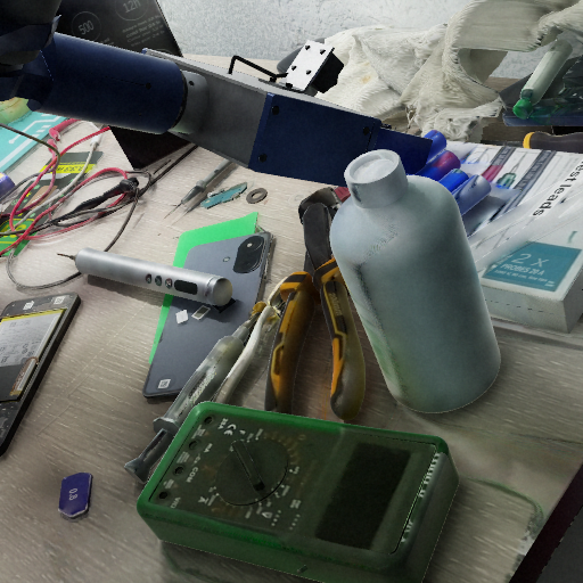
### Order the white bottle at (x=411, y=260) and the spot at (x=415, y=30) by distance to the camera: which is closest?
Pretty sure it's the white bottle at (x=411, y=260).

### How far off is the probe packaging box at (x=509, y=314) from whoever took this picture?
58.1 cm.

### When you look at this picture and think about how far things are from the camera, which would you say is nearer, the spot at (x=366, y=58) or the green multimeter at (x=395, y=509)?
That's the green multimeter at (x=395, y=509).

